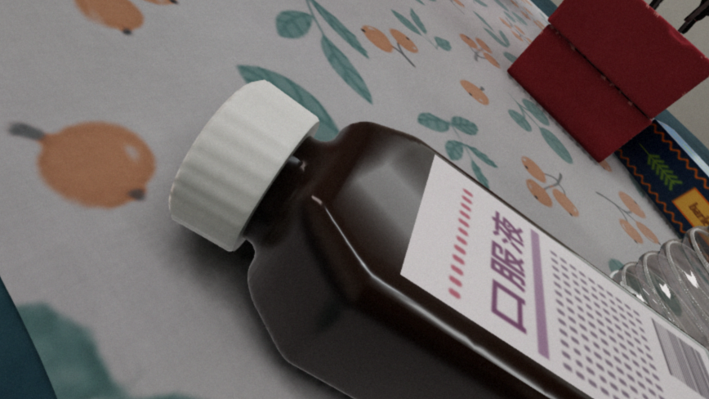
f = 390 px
<question>What is the true length of the red block at (578, 81), not its size in pixels? Use centimeters.</question>
<answer>11.4 cm</answer>
<question>Work out how far the red block at (578, 81) is from the camera's viewpoint. Use centimeters.</question>
<answer>31.9 cm</answer>
